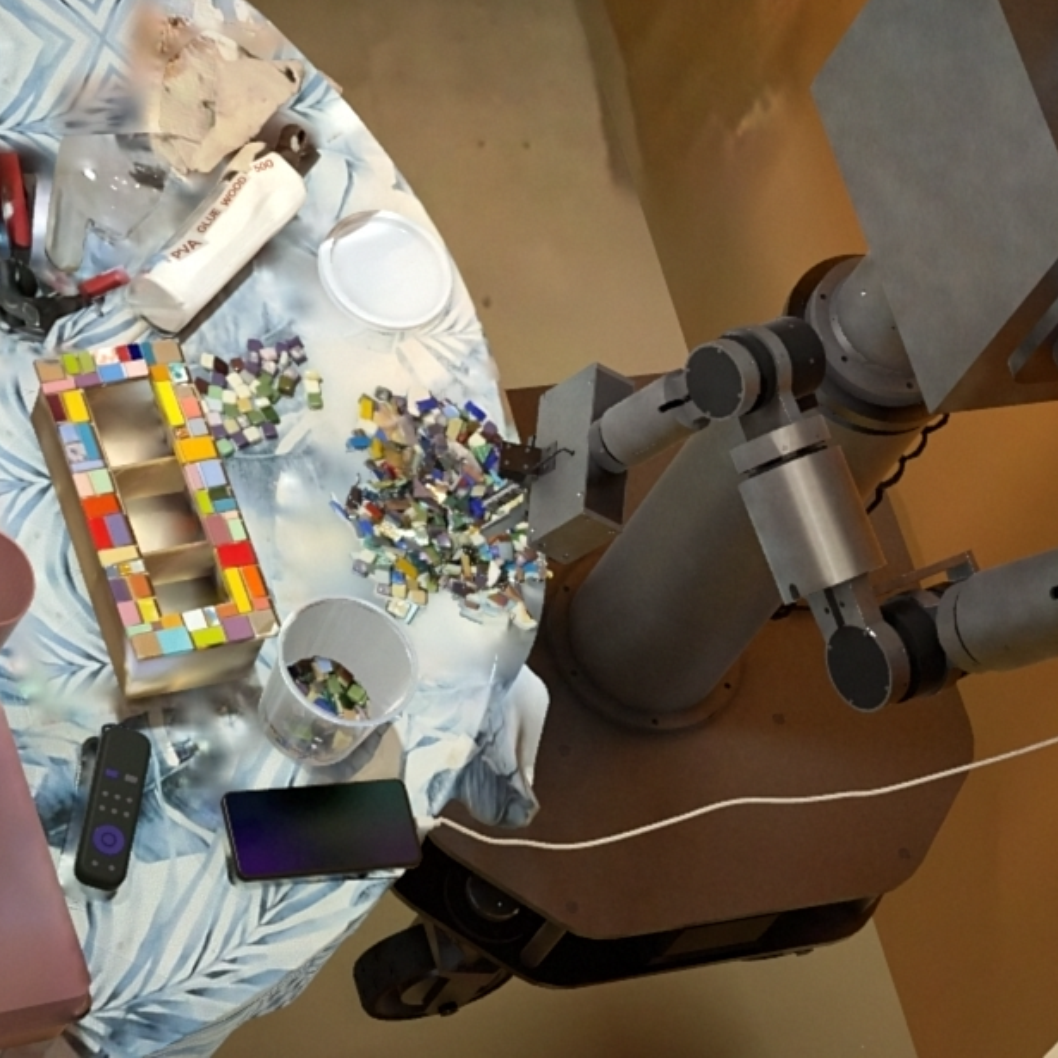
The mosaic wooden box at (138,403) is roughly 0.14 meters across.
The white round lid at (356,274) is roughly 0.12 meters across.
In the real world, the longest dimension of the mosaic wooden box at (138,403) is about 0.29 meters.
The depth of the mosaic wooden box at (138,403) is 3.96 meters.
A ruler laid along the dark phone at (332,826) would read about 0.16 meters.
